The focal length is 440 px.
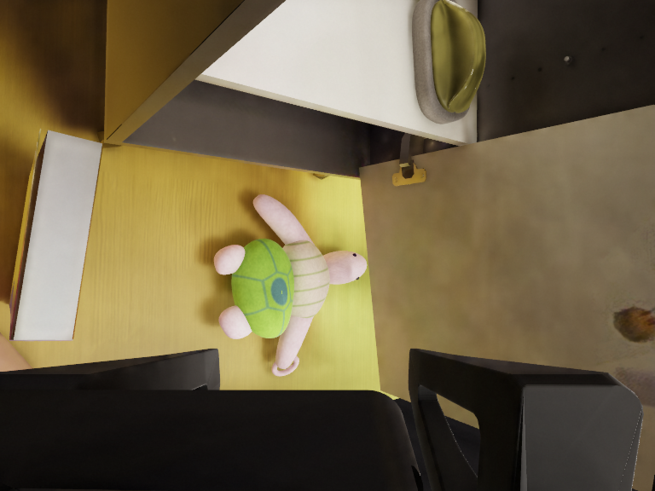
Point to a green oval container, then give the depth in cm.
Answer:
(440, 101), 47.3 cm

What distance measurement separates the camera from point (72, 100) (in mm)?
576

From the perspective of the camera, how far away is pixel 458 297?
1.868 ft

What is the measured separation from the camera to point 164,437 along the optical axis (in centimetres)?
6.1

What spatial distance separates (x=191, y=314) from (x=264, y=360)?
6.13 inches

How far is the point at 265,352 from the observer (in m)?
0.747

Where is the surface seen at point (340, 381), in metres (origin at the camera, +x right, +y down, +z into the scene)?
(0.026, 0.263, 0.844)

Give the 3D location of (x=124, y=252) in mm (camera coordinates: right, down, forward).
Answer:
(-285, 10, 613)

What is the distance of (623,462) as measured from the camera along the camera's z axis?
2.83 inches

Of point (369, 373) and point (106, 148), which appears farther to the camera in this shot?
point (369, 373)

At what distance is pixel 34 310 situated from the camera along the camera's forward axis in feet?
1.078

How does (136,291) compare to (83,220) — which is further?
(136,291)

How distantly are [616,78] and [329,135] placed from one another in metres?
0.364

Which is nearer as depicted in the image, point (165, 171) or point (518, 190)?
point (518, 190)

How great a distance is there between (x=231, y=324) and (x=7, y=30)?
1.524ft

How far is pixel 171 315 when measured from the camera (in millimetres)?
652

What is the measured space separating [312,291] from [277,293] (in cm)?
7.4

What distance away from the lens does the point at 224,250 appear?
2.085ft
